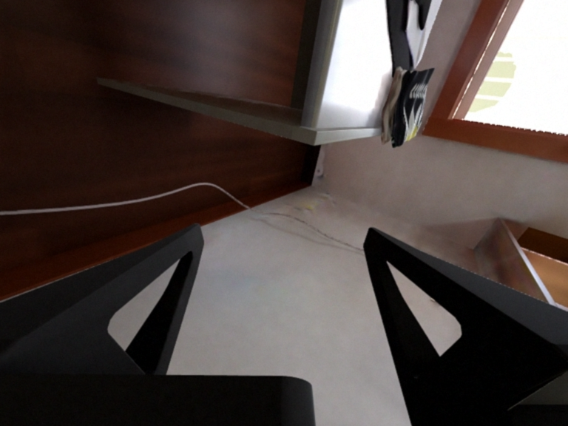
<question>how far do I still have to push forward to be even with the spot at <322, 20>
(in mm)</question>
<answer>217</answer>
<question>right of the claw: the spot at <332, 92>?</question>
<answer>yep</answer>
<question>How far would the fingers have to move in a straight line to touch the spot at <381, 63>, in mm?</question>
<answer>415</answer>
<question>The spot at <322, 20> on the left side of the tool?</question>
<answer>nope</answer>
